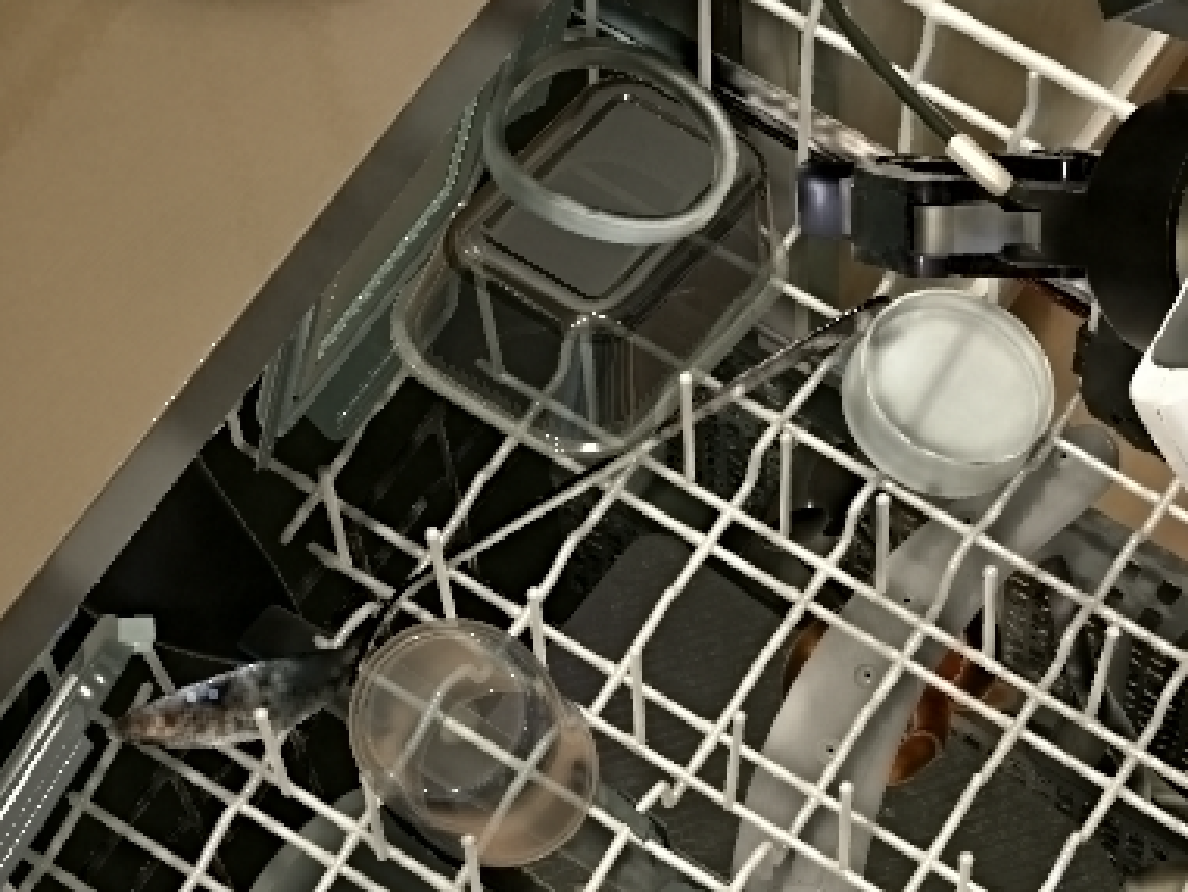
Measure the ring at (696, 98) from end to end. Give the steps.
Physical span ≈ 9.2 cm
Endpoints: (499, 85), (722, 197)
Span in the image = √((722 - 499)² + (197 - 85)²) = 250 px
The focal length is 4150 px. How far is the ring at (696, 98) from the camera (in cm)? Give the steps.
Distance from the camera = focal length · physical span / span in the image = 4150 · 9.2 / 250 = 152.7 cm
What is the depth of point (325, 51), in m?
1.207
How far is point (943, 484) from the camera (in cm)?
147.0
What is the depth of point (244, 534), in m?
1.478
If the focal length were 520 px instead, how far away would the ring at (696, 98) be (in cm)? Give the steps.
Distance from the camera = focal length · physical span / span in the image = 520 · 9.2 / 250 = 19.1 cm
